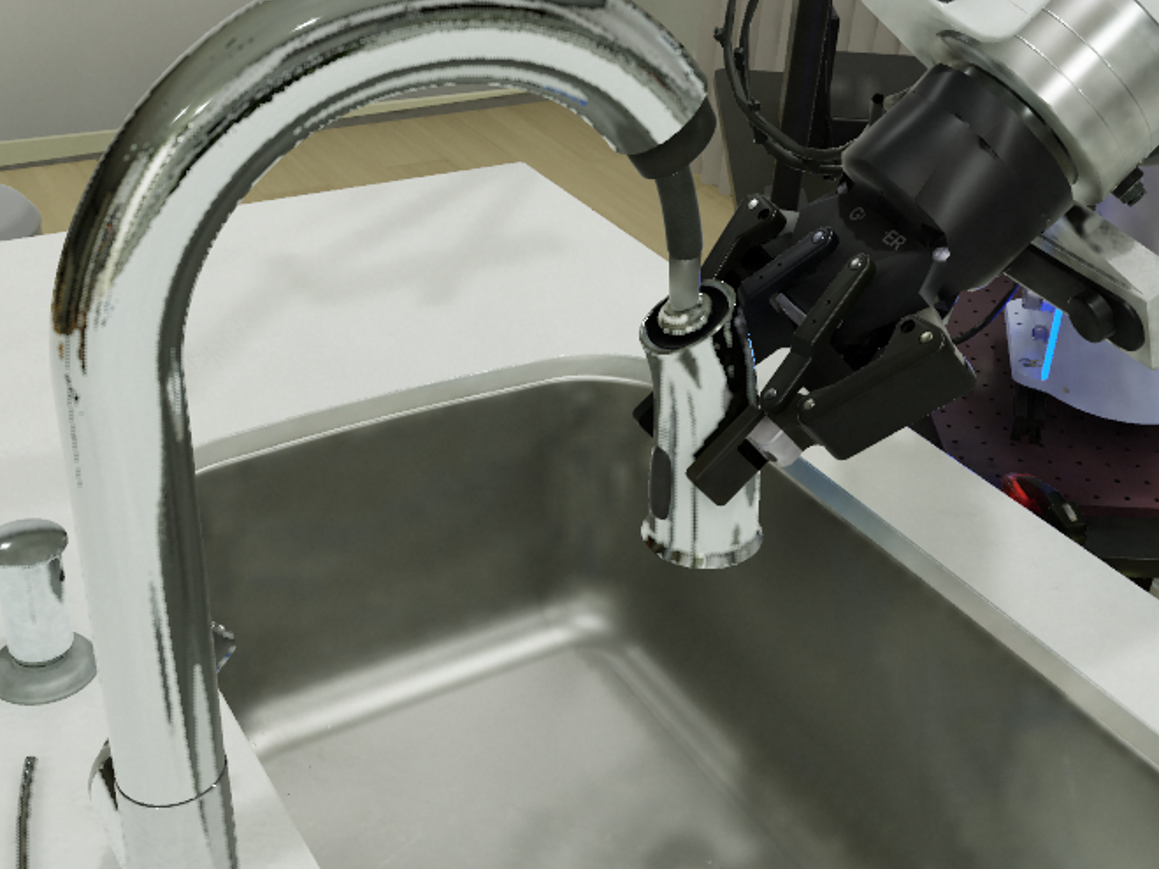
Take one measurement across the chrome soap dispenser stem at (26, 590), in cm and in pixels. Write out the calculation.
Physical span ≈ 7.0 cm
Edge pixels: (23, 519), (30, 661)
Span in pixels = √((30 - 23)² + (661 - 519)²) = 142 px
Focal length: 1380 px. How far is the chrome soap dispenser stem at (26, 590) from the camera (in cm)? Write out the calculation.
Distance = focal length × physical span / span in pixels = 1380 × 7.0 / 142 = 68.0 cm
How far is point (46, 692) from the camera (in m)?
0.670
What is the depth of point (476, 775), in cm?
97.6
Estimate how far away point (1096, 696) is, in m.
0.749
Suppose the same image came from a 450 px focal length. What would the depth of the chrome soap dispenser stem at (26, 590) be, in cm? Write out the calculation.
Distance = focal length × physical span / span in pixels = 450 × 7.0 / 142 = 22.2 cm
